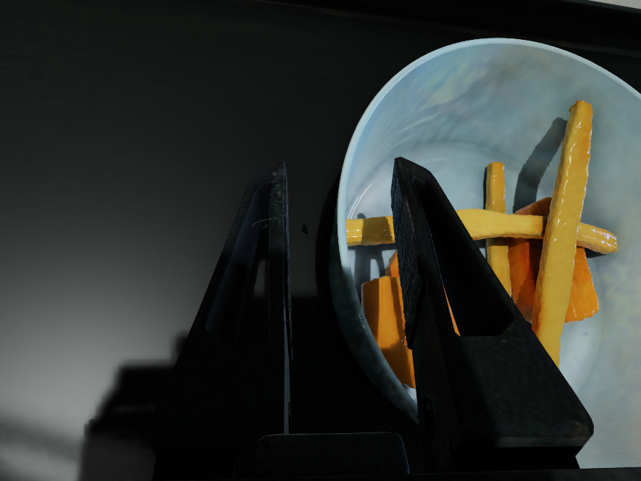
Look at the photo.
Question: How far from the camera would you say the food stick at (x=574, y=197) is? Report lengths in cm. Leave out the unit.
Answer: 15.6

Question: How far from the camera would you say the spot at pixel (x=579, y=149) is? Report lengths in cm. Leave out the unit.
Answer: 15.6

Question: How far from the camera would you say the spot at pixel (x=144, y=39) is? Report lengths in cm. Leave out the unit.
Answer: 17.2

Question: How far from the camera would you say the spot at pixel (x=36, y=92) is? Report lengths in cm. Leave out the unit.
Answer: 15.7

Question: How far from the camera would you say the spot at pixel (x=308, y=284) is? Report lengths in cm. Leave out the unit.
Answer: 16.4

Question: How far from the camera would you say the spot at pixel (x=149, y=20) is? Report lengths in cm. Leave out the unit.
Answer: 17.4

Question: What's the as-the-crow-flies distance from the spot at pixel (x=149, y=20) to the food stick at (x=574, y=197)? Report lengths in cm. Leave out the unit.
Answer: 14.8

